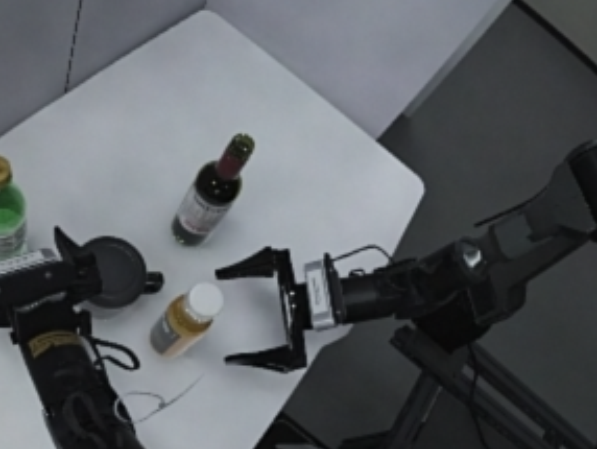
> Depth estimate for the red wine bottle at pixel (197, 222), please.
27.1in.
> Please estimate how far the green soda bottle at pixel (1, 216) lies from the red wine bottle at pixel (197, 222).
10.9in.
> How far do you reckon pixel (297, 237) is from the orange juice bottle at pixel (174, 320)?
13.1in.
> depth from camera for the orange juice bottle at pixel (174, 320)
22.1in.
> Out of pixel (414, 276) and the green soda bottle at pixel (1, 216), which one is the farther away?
Pixel (414, 276).
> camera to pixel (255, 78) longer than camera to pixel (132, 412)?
Yes.
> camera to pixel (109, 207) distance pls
28.6in.
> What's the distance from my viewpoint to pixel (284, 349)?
22.2in.
